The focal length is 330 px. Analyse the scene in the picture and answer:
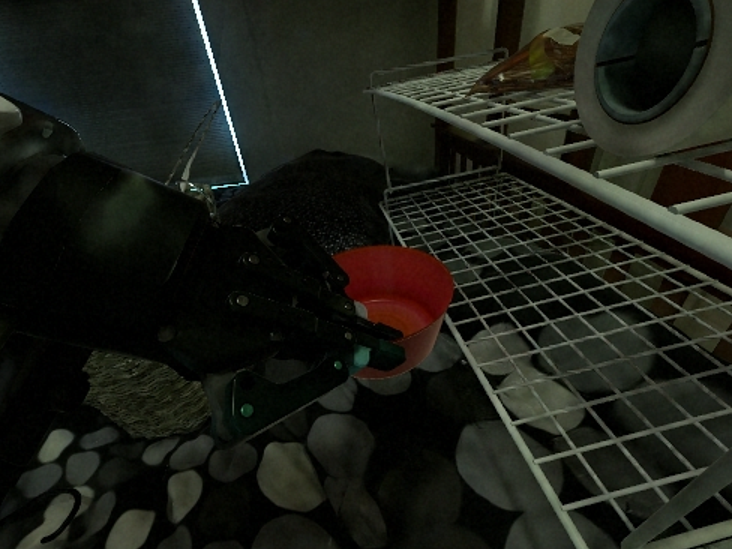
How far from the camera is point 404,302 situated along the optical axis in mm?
295

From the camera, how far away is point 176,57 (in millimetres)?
1101

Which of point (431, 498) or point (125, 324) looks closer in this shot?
point (125, 324)

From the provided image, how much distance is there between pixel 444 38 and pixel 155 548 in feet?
4.658

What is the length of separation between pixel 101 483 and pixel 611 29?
57.5 centimetres

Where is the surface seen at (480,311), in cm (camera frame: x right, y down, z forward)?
(18.7, 6.0, 53.5)

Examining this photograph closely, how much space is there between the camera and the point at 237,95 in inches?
47.80

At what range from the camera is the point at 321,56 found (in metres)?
1.194

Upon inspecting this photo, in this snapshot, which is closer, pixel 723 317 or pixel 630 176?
pixel 723 317

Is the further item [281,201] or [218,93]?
[218,93]

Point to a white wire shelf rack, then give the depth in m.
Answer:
(686,462), 0.197 m

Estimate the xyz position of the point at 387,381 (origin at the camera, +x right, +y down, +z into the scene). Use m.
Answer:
(0.030, 0.152, 0.460)

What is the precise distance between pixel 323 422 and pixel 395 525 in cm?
13.7

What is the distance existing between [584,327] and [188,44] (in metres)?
1.379

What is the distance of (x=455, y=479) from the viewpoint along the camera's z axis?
33.8cm

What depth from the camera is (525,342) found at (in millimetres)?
470

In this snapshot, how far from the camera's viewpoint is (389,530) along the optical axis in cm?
32.5

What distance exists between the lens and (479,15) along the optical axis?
1209mm

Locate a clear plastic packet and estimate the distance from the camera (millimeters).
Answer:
(557, 44), 205 millimeters
